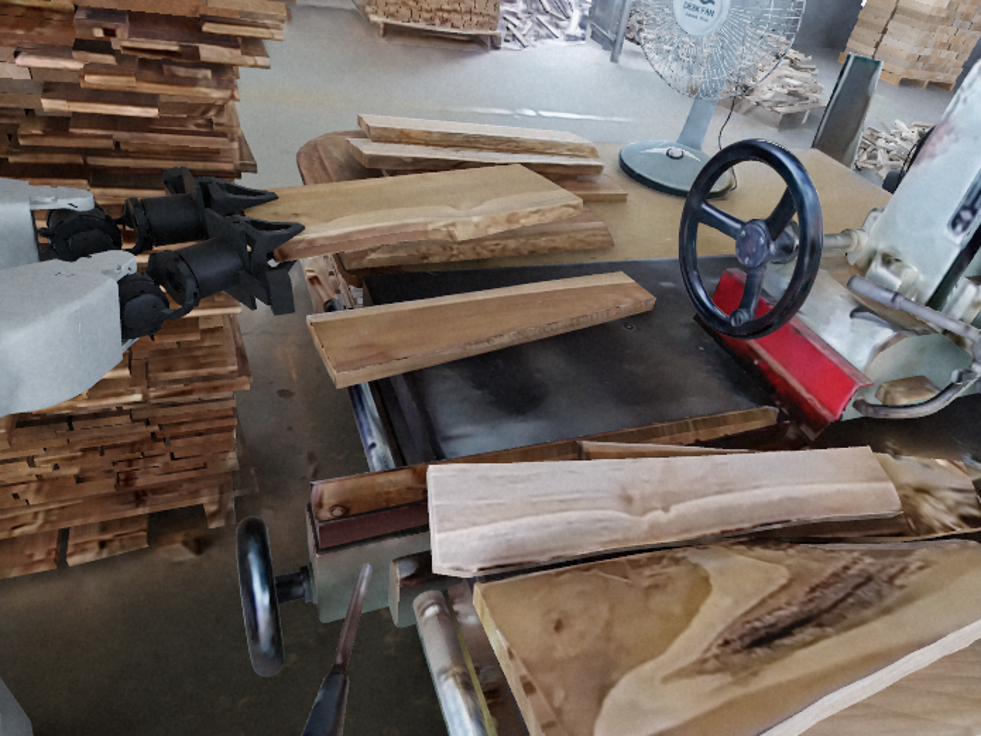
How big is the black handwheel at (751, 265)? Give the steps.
Real span ≈ 21.9 cm
Edge pixels: (751, 138), (751, 339)
Apparent span = 339 - 138 = 201 px
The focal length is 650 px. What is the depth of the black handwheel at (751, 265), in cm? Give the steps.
Distance = focal length * real span / apparent span = 650 * 21.9 / 201 = 70.8 cm
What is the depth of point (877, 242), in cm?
79.9
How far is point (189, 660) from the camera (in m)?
1.331
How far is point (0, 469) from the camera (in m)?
1.320
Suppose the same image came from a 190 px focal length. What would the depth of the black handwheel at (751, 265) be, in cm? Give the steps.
Distance = focal length * real span / apparent span = 190 * 21.9 / 201 = 20.7 cm
